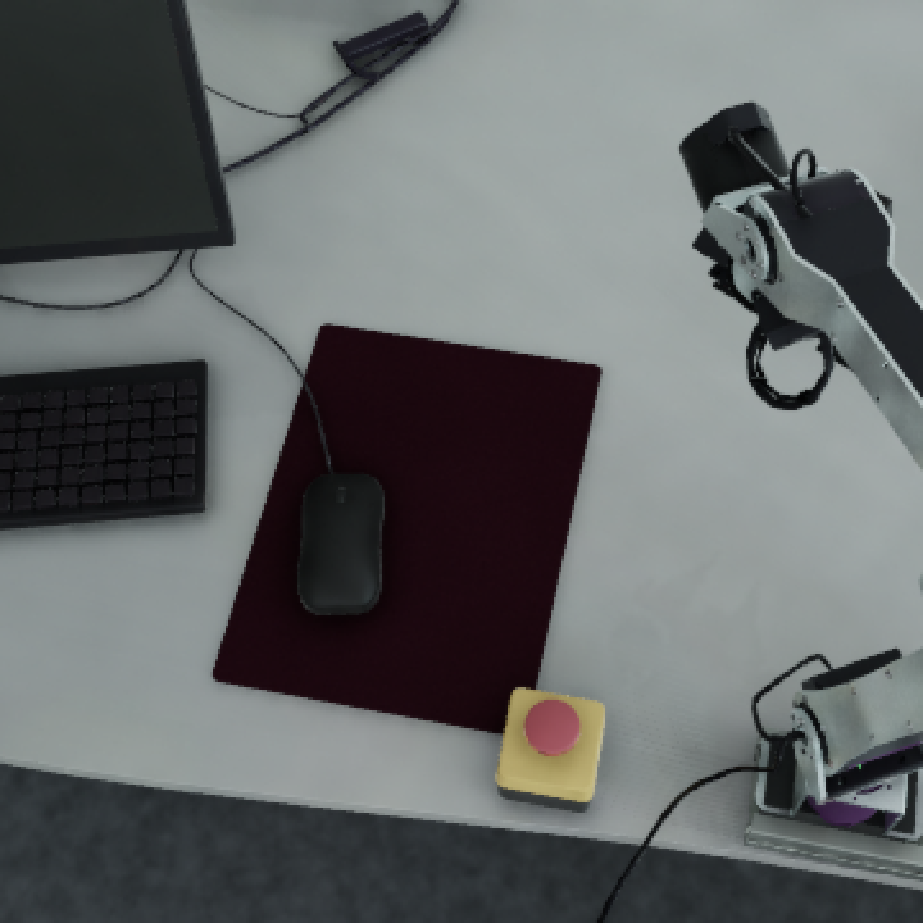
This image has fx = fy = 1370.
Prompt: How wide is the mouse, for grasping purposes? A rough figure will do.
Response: roughly 0.06 meters

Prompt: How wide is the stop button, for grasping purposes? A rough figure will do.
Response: roughly 0.07 meters

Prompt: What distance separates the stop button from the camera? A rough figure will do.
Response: roughly 0.99 meters

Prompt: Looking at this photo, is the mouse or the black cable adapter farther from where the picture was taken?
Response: the black cable adapter

